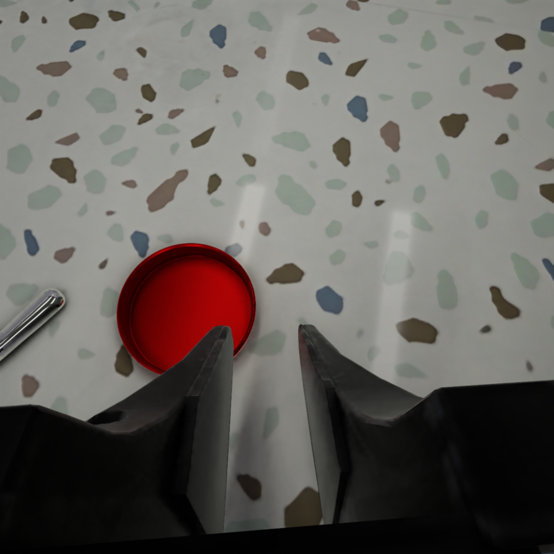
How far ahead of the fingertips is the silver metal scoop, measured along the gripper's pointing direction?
38 millimetres
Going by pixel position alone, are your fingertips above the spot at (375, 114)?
no
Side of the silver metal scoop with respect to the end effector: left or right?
left
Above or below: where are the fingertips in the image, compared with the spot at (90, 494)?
above
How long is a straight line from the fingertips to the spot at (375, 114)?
165 millimetres
